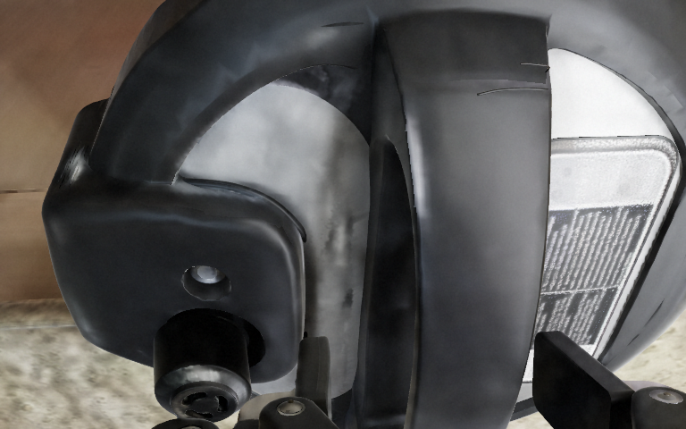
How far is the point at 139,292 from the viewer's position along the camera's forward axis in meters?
0.18

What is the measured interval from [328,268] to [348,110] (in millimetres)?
55

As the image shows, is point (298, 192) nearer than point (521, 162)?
No

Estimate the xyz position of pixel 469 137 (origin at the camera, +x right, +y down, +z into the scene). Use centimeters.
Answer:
(2.8, -1.7, 13.3)

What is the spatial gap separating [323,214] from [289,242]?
1.4 centimetres

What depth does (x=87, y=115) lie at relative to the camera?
19.8 centimetres

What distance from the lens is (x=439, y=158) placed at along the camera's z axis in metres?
0.13

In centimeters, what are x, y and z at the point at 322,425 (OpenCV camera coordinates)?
(-0.4, 3.9, 10.9)

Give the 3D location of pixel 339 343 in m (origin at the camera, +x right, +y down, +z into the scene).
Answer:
(-0.001, 0.046, 0.212)

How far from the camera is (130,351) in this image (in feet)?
0.67

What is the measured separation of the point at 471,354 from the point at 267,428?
0.06 m

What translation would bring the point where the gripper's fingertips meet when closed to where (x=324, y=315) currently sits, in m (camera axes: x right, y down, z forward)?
(-0.031, -0.007, 0.035)

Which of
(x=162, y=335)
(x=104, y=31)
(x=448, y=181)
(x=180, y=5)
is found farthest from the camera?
(x=104, y=31)

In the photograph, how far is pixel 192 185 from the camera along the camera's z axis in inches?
6.82

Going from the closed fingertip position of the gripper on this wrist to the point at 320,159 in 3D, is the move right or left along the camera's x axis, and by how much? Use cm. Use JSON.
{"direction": "left", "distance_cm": 3.1}

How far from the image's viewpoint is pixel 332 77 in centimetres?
15.4

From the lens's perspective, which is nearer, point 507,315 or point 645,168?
point 507,315

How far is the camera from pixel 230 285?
17.9 cm

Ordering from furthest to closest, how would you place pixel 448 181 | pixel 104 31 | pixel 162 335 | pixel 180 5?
pixel 104 31 > pixel 162 335 > pixel 180 5 > pixel 448 181

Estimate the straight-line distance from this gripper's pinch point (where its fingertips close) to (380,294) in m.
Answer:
0.03

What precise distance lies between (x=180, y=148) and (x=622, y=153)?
126mm

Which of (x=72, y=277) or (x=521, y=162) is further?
(x=72, y=277)

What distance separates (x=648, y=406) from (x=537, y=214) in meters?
0.04

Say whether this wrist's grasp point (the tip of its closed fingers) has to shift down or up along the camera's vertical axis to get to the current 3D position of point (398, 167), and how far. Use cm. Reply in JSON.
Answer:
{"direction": "up", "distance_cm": 5.4}

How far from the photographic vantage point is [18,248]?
364 mm

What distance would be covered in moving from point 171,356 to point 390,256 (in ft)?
0.23

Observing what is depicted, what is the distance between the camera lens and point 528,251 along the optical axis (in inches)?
5.40
